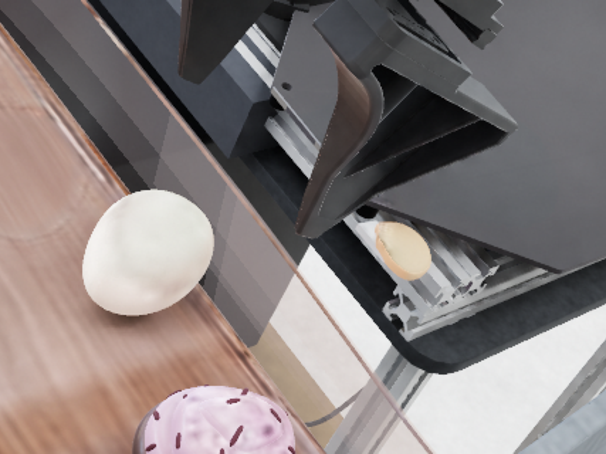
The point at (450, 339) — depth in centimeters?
59.9 centimeters.
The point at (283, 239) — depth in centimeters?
104.0 centimeters.
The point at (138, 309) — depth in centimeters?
46.3 centimeters.
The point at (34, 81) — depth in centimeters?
54.8 centimeters.
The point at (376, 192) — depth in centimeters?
44.7 centimeters.
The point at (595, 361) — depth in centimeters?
90.5 centimeters.
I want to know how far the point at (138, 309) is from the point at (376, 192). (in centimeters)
They're about 9.2 centimeters apart.
